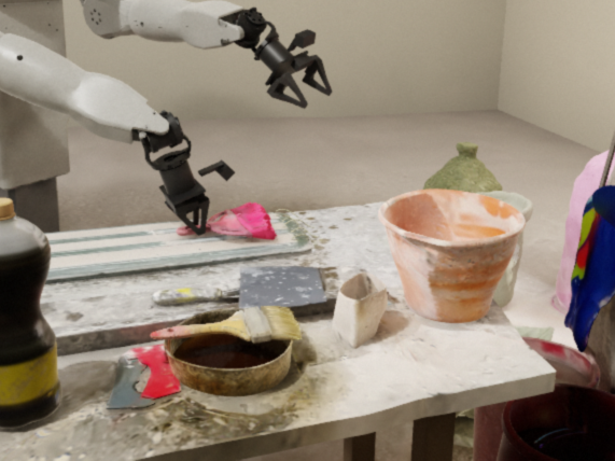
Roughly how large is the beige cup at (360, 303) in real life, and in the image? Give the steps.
Real size ≈ 12.4 cm
Edge pixels: (343, 344), (373, 274)
Size in the image = √((373 - 343)² + (344 - 274)²) = 76 px
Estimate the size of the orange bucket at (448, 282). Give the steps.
Real size ≈ 21.5 cm
Edge pixels: (381, 224), (502, 276)
Size in the image = √((502 - 381)² + (276 - 224)²) = 132 px
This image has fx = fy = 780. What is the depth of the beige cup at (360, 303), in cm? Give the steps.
Depth = focal length · real size / size in the image = 780 · 12.4 / 76 = 127.3 cm
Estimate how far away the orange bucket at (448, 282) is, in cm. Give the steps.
Depth = focal length · real size / size in the image = 780 · 21.5 / 132 = 127.0 cm
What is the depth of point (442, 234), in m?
1.42
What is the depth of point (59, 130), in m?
1.73
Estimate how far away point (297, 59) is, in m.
1.65
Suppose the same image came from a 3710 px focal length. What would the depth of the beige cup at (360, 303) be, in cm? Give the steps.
Depth = focal length · real size / size in the image = 3710 · 12.4 / 76 = 605.3 cm
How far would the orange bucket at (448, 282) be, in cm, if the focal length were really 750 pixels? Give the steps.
Depth = focal length · real size / size in the image = 750 · 21.5 / 132 = 122.2 cm
